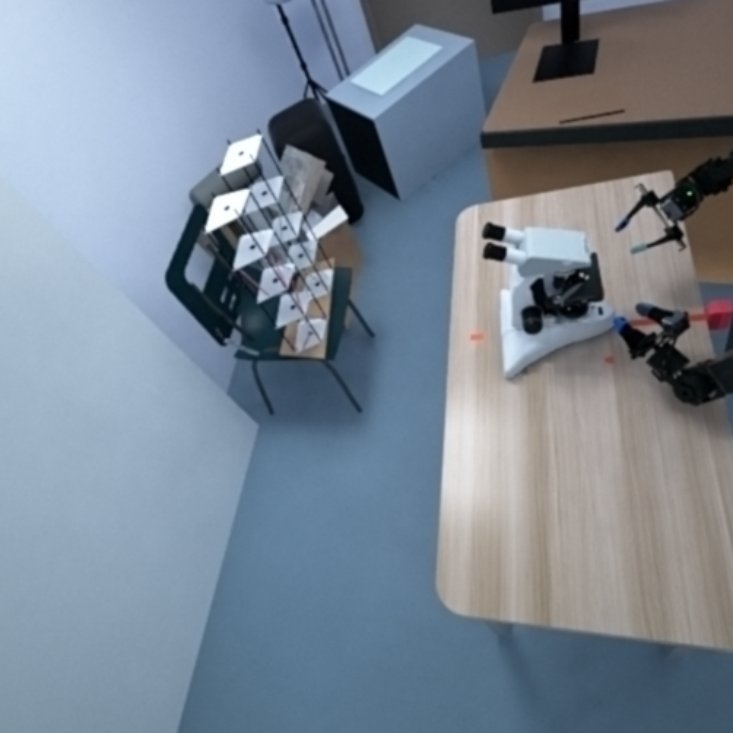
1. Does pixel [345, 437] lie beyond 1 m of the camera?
yes
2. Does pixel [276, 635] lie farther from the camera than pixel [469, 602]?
yes
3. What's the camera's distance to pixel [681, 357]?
The depth is 1.10 m.
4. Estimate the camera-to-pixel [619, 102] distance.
About 1.75 m from the camera.
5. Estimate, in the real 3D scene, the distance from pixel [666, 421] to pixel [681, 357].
0.15 m
